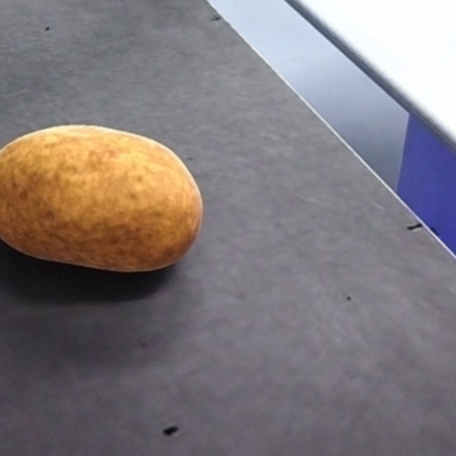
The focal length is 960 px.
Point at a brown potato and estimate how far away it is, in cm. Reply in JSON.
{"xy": [70, 217], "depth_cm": 37.5}
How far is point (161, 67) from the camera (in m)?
0.55
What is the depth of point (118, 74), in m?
0.54
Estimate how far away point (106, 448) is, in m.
0.34
